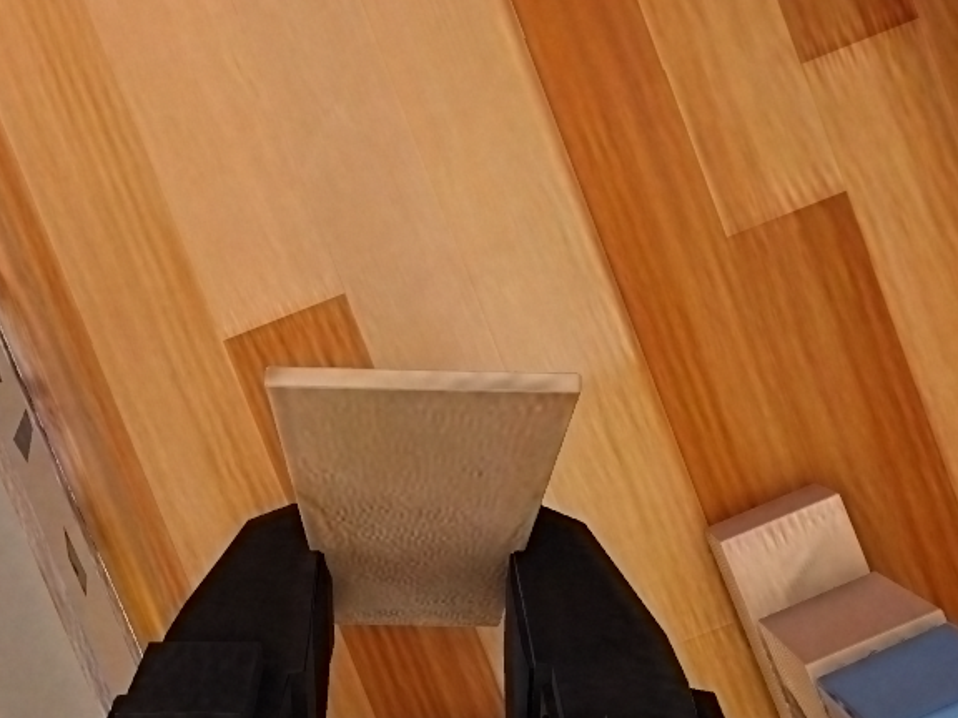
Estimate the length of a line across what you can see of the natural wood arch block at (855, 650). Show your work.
True size ≈ 3.8 cm
Endpoints: (783, 681), (944, 613)
Size in the image = √((944 − 783)² + (681 − 613)²) = 175 px
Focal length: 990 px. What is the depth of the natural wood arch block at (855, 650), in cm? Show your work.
Distance from the camera = focal length × true size / size in the image = 990 × 3.8 / 175 = 21.5 cm
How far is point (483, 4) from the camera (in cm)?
23.3
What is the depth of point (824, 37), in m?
0.233
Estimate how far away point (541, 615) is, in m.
0.117
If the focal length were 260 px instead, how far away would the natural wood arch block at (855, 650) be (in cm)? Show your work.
Distance from the camera = focal length × true size / size in the image = 260 × 3.8 / 175 = 5.6 cm
